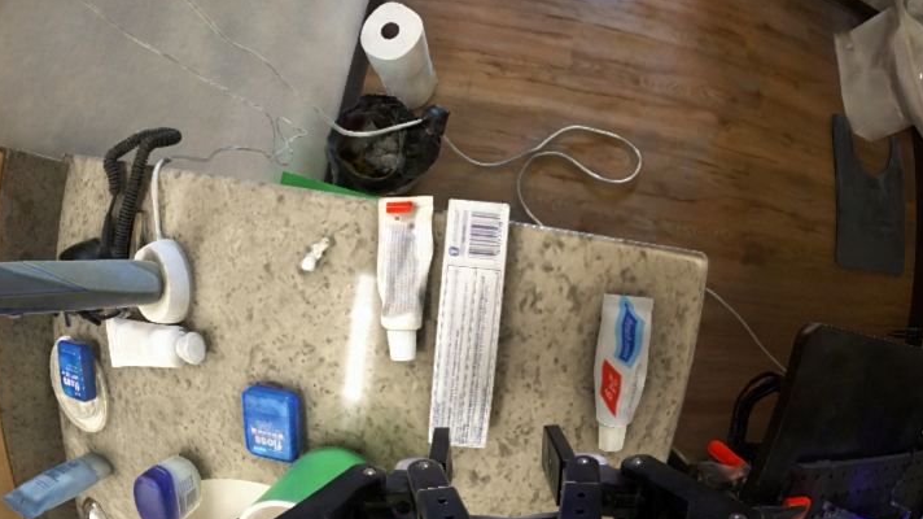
pixel (136, 187) lateral offset from the jaws (cm; use signs: + is left): 26.9
the light blue tube seen at (83, 476) lateral offset from the jaws (cm; use signs: + is left): 34.9
the long toothpaste box seen at (466, 229) lateral offset from the jaws (cm; use signs: + is left): 1.4
pixel (160, 315) lateral offset from the jaws (cm; count left as positive): 22.8
pixel (106, 424) lateral offset from the jaws (cm; count left as positive): 34.3
